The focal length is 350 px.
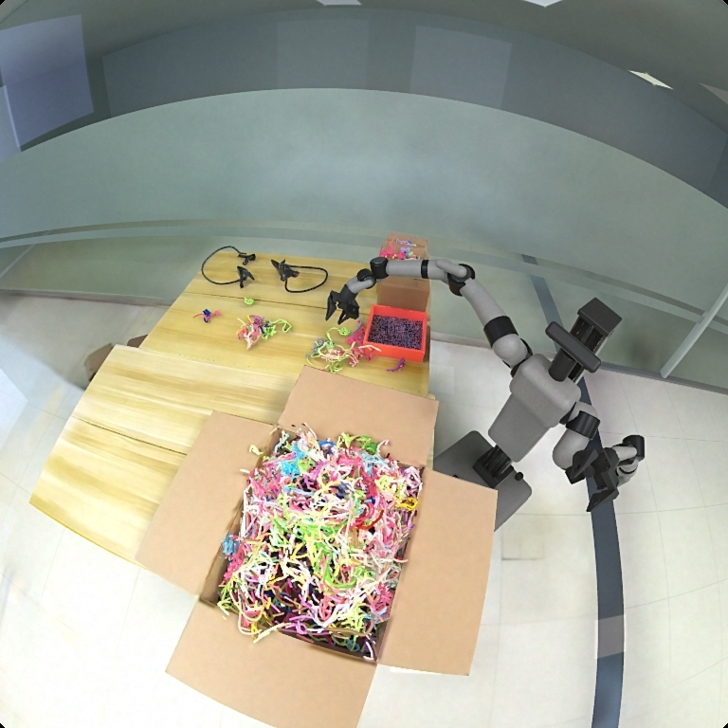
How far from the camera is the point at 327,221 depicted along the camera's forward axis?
1.926 meters

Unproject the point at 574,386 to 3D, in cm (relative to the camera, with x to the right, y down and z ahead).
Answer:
(60.3, 6.4, 88.4)

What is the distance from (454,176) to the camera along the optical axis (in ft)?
5.295

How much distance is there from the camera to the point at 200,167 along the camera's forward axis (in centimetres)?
170.9

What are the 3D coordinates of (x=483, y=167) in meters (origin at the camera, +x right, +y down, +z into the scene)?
(0.615, -1.008, 1.542)

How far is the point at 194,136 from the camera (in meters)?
1.560

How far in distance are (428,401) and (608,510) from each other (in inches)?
64.24

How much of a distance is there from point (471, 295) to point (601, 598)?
176.6 cm

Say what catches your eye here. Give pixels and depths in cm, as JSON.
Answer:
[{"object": "red rectangular container", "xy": [409, 356], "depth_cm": 132.1}]

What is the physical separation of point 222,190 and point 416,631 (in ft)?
7.364

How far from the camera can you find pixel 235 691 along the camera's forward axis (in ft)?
1.476

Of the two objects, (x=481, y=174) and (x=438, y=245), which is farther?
(x=438, y=245)

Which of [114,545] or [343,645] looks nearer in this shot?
[343,645]

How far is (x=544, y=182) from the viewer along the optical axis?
4.998ft

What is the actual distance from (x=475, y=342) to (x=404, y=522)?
187.0 cm

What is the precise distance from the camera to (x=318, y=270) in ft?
5.598

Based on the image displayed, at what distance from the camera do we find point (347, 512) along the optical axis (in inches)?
26.08

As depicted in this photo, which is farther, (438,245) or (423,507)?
(438,245)
